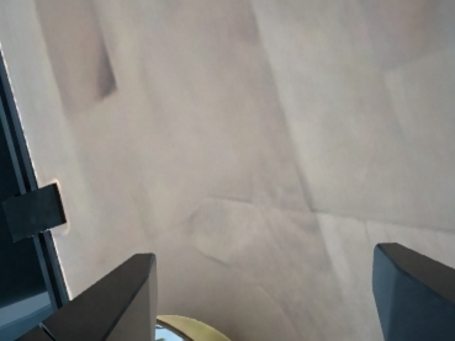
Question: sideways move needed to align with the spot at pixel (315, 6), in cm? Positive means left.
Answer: -3.4

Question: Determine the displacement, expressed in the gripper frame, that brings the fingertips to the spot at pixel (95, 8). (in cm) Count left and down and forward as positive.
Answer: [+7.3, -4.1, +22.3]

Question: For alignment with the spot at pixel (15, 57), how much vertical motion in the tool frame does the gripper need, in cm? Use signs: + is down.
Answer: -0.9

